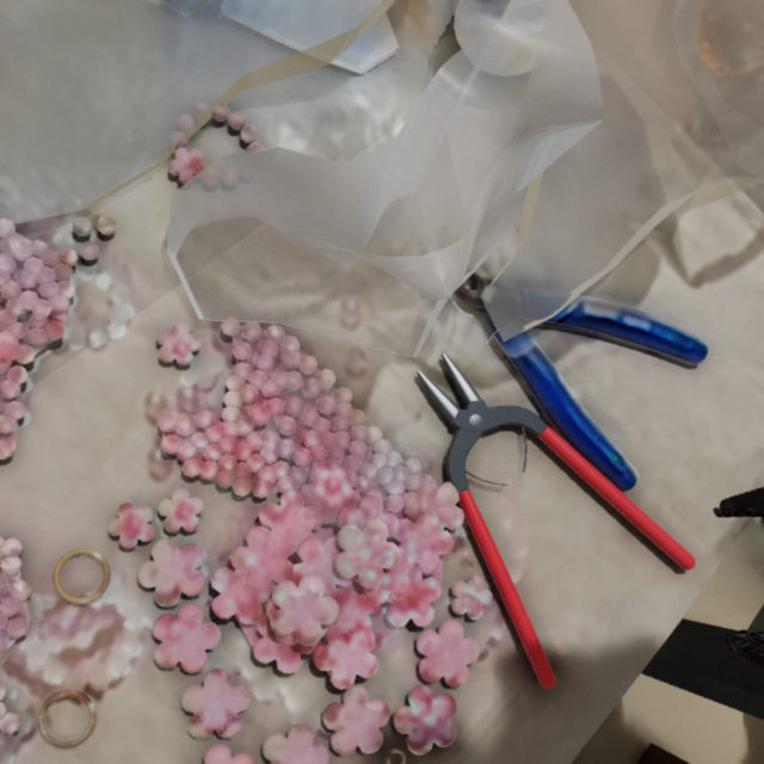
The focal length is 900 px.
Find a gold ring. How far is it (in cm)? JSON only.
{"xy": [65, 694], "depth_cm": 36.3}
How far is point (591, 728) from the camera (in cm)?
39.9
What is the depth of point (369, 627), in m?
0.379
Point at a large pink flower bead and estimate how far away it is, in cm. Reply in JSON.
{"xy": [299, 603], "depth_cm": 36.4}
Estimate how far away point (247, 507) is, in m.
0.389
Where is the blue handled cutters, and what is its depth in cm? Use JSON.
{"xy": [601, 456], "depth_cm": 40.8}
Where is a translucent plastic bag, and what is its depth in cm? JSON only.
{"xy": [225, 225], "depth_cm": 37.5}
